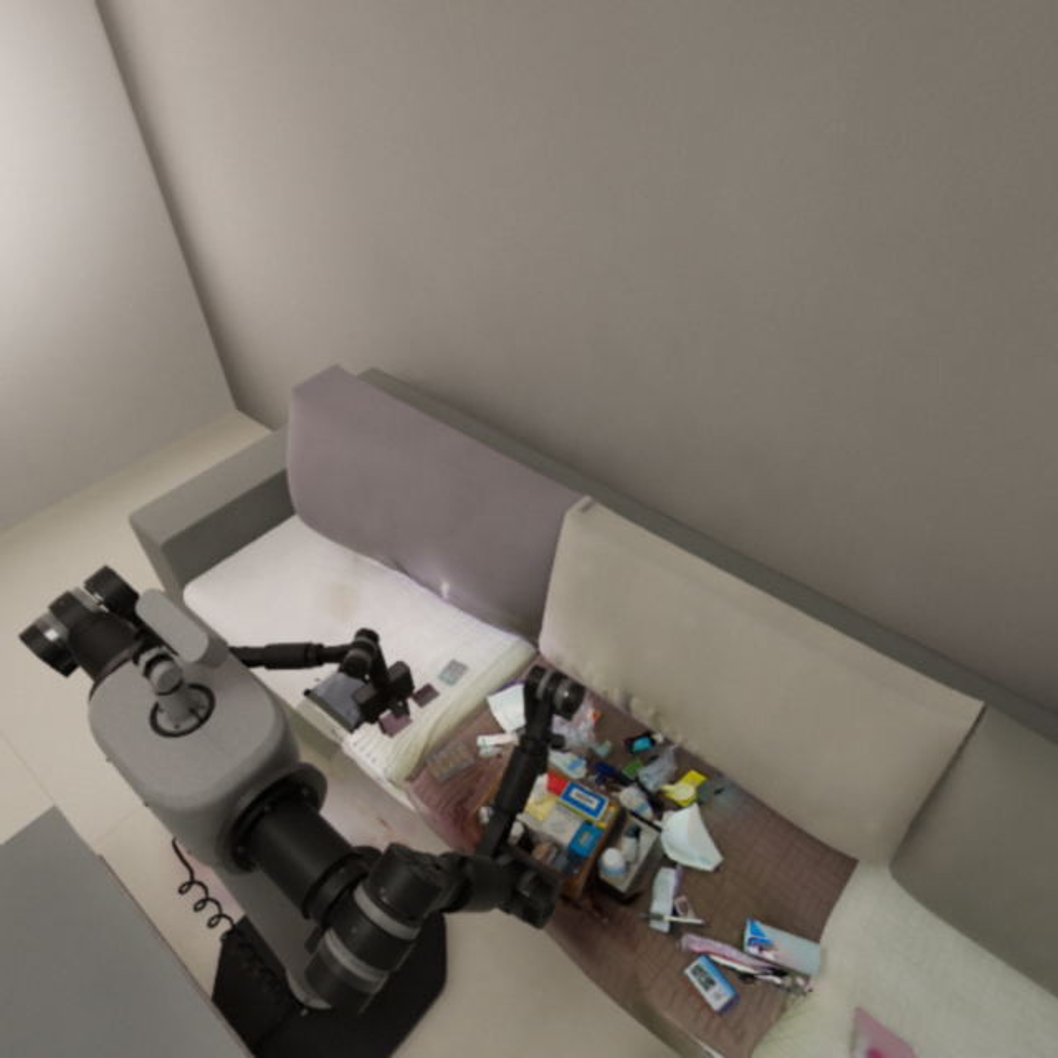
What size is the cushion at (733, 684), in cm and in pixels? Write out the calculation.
Actual size ≈ 89.9 cm
Endpoints: (548, 587), (933, 788)
Size in the image = √((933 - 548)² + (788 - 587)²) = 434 px
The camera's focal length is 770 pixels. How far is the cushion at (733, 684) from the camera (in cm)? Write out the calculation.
Distance = focal length × actual size / size in the image = 770 × 89.9 / 434 = 159.5 cm
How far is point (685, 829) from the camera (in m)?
1.71
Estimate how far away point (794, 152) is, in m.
1.33
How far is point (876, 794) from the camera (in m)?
1.50
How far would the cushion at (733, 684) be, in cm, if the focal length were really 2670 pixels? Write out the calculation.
Distance = focal length × actual size / size in the image = 2670 × 89.9 / 434 = 553.1 cm
